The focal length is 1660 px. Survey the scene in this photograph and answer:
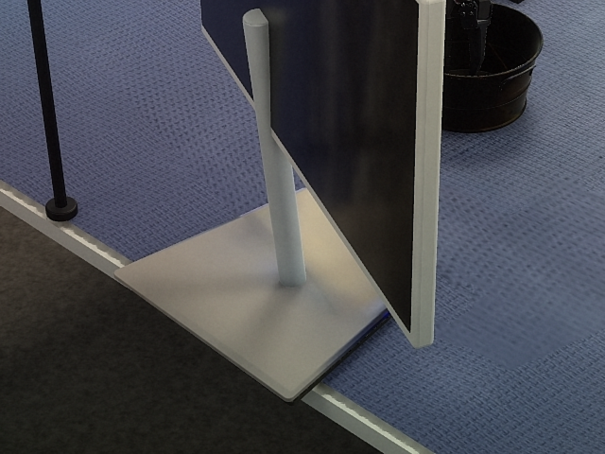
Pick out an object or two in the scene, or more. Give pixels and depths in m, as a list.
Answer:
- computer monitor [323, 237]: 1.770 m

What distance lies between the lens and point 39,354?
275.3 cm

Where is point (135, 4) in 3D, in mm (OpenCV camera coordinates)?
(-221, -295, 2203)

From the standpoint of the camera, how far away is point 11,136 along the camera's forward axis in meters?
1.960

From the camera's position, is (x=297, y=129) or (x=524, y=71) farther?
(x=524, y=71)

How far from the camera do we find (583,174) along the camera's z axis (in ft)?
6.158

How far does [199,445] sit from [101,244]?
840 millimetres

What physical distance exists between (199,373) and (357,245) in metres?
1.344

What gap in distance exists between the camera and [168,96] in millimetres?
2024

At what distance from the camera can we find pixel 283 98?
1505 mm

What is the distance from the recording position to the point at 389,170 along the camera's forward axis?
4.198 feet

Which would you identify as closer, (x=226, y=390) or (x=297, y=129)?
(x=297, y=129)

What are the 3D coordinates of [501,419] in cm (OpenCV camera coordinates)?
(18.7, 18.1, 156.6)

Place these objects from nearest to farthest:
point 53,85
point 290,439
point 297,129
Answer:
point 297,129 → point 53,85 → point 290,439

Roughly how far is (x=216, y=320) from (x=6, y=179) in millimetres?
369

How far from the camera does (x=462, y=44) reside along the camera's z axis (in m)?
2.042

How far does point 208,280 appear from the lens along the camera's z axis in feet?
5.628

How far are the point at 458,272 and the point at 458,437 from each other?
244 millimetres
